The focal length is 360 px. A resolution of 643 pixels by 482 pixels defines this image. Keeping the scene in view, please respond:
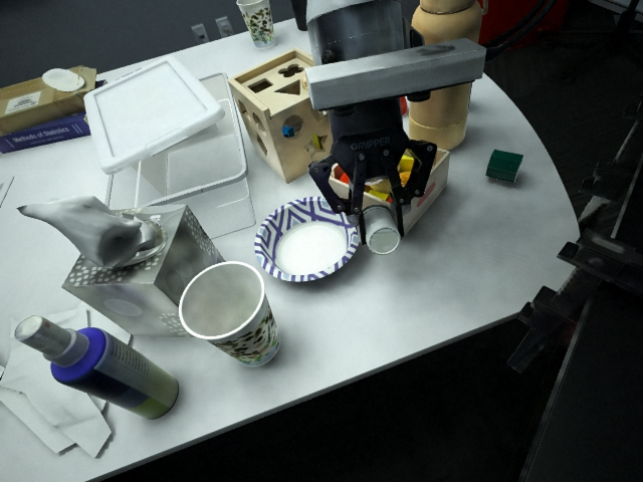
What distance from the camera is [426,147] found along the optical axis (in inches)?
14.50

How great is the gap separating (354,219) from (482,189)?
0.25m

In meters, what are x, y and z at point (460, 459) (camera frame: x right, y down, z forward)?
(0.354, 0.556, 0.905)

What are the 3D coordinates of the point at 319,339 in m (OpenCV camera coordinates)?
(-0.002, 0.120, 0.430)

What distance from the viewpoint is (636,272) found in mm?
233

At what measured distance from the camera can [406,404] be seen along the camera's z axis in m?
1.01

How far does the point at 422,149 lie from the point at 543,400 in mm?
858

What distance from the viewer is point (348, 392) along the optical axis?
105.3cm

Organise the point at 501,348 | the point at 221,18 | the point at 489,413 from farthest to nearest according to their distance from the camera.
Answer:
the point at 221,18 → the point at 501,348 → the point at 489,413

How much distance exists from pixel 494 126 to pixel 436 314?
0.39 metres

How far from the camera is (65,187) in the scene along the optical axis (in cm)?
73.0

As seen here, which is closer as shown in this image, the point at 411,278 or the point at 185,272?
the point at 185,272

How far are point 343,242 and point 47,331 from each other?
1.139 ft

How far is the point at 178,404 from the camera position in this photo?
41.1 centimetres

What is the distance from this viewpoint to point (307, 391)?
39.4 cm

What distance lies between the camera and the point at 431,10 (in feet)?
1.48

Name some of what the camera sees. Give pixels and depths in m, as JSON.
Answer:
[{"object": "small cup", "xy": [379, 231], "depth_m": 0.391}, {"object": "paper cup", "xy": [236, 316], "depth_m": 0.439}, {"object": "spray bottle", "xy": [145, 397], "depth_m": 0.367}, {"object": "textbook", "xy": [24, 137], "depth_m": 0.837}, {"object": "tissue", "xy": [90, 232], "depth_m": 0.330}, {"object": "white plastic lid", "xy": [173, 96], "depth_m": 0.626}]

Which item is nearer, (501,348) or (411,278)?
(411,278)
